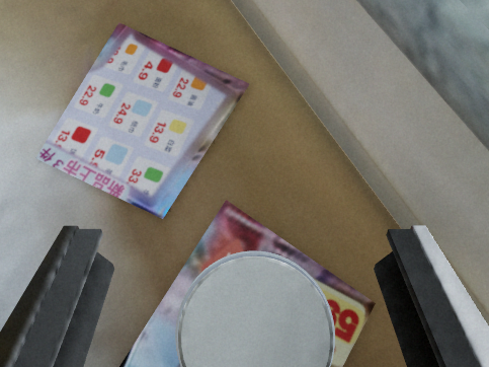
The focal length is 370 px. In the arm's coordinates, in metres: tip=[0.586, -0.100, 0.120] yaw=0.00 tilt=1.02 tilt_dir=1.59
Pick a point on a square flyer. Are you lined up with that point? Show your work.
Square flyer: at (143, 99)
Spot straight below the gripper: (247, 262)
Gap right in the image ≈ -0.088 m
Gap up in the image ≈ 0.137 m
Image right, in the arm's axes = (cos(yaw), sin(yaw)) = (cos(0.00), sin(0.00)) = (1.000, 0.000)
Image up, in the arm's axes = (-sin(yaw), cos(yaw)) = (0.000, 1.000)
Move = gap right · image right + gap up · image up = -0.088 · (1.000, 0.000) + 0.137 · (0.000, 1.000) = (-0.088, 0.137) m
Goal = tip + move = (0.586, -0.100) + (-0.088, 0.137) = (0.498, 0.037) m
Length of the move = √((-0.088)² + 0.137²) = 0.163 m
Lined up (within 0.02 m)? 0.163 ≥ 0.02, so no
